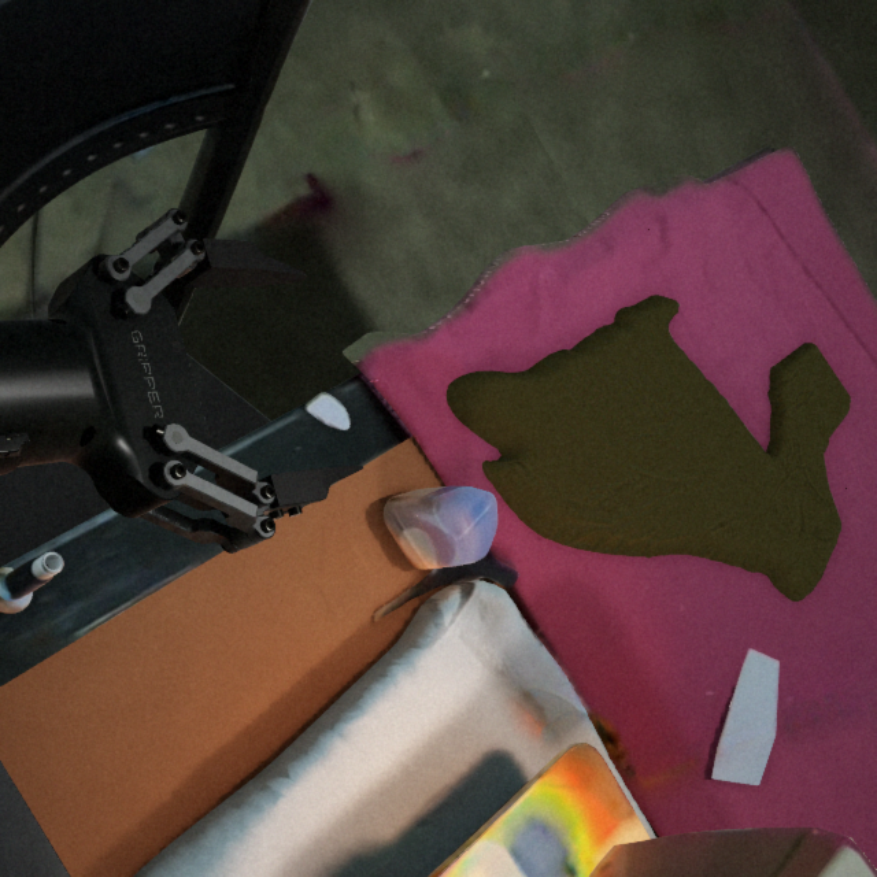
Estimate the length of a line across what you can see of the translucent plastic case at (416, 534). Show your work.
Physical size ≈ 5.2 cm
Opposite edges: (413, 490), (420, 568)
Apparent size = sqrt((420 - 413)^2 + (568 - 490)^2) = 78 px
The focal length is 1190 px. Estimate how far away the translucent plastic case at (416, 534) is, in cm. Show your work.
Distance from the camera = focal length * physical size / apparent size = 1190 * 5.2 / 78 = 79.3 cm
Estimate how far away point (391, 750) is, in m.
0.71
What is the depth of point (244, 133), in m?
0.88
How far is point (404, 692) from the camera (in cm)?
72.4
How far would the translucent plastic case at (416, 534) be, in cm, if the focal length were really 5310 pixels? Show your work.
Distance from the camera = focal length * physical size / apparent size = 5310 * 5.2 / 78 = 354.0 cm
